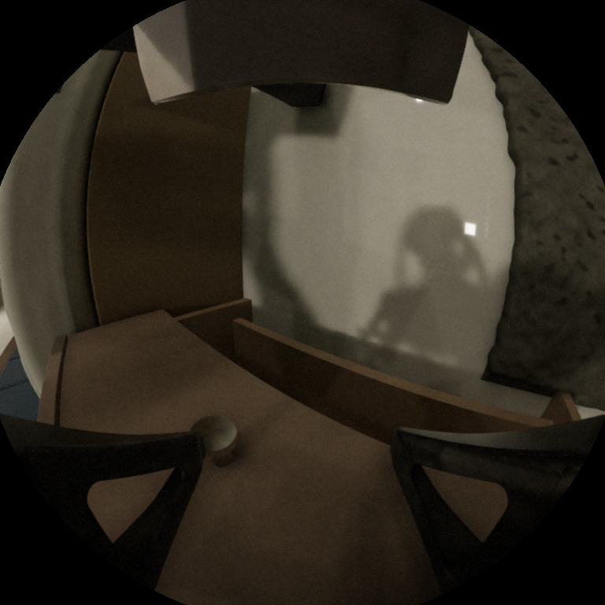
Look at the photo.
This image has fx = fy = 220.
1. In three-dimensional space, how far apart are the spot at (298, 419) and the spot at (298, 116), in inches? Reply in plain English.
A string stretched from the spot at (298, 419) to the spot at (298, 116) would measure 15.1 inches.
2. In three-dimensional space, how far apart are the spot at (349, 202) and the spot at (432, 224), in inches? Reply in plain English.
A string stretched from the spot at (349, 202) to the spot at (432, 224) would measure 4.2 inches.
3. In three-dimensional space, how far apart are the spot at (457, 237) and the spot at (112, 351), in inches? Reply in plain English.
A string stretched from the spot at (457, 237) to the spot at (112, 351) would measure 14.8 inches.
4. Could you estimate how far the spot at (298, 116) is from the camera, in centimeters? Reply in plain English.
Measured from the camera, the spot at (298, 116) is 26.2 centimeters away.
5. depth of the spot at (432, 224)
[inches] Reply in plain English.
The camera sees the spot at (432, 224) at a depth of 7.9 inches.
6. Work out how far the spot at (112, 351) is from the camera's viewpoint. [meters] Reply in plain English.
The distance from the camera to the spot at (112, 351) is 0.166 meters.
